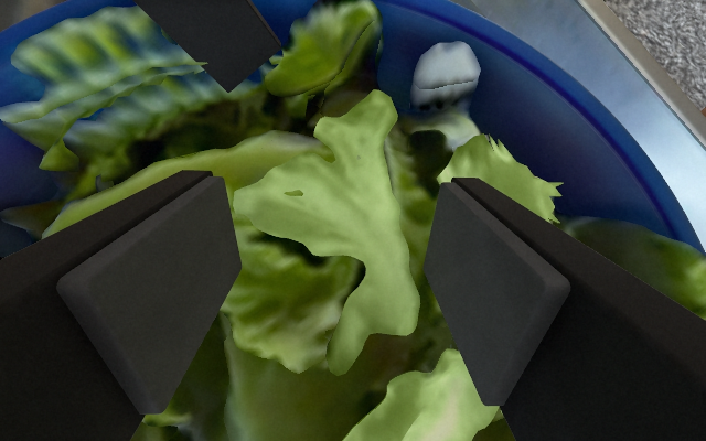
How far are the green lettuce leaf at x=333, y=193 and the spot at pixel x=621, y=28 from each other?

They're about 26.7 cm apart.

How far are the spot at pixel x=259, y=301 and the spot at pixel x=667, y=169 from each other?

They're about 31.7 cm apart.

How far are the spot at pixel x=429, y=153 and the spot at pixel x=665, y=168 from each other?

They're about 25.2 cm apart.

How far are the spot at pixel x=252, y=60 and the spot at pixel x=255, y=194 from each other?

They're about 5.8 cm apart.

